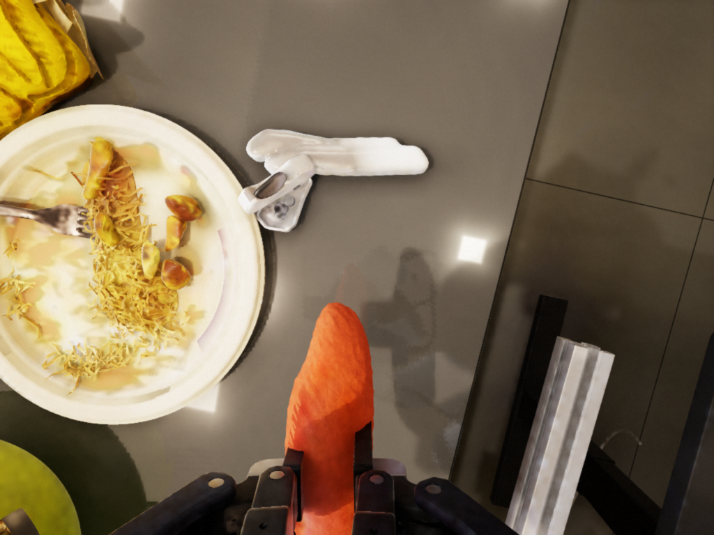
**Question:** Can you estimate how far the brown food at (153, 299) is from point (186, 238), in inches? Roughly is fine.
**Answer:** 2 inches

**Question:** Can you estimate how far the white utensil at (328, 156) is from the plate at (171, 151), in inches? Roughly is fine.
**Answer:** 4 inches

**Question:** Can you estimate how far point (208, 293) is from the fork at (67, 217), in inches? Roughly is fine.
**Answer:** 5 inches

